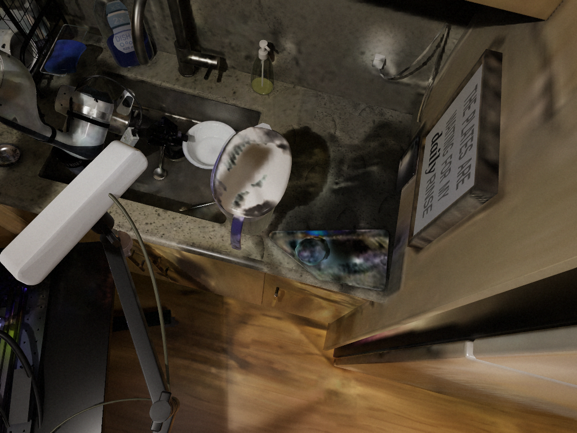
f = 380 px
[INFO] the tap spout seen at (138, 26) camera depth: 822 mm
[INFO] the blue sponge seen at (67, 54) distance from lens: 1060 mm
[INFO] distance from camera to the point at (138, 343): 474 mm
[INFO] sensor-to-dish rack seen at (43, 44) distance: 1126 mm
[INFO] distance camera to the point at (218, 214): 1173 mm
[INFO] range the point at (61, 109) to the blue sponge seen at (67, 54): 194 mm
[INFO] 3D dist the tap spout seen at (138, 26) to the dish rack seen at (43, 44): 517 mm
[INFO] the pitcher lid seen at (258, 185) depth from viewpoint: 760 mm
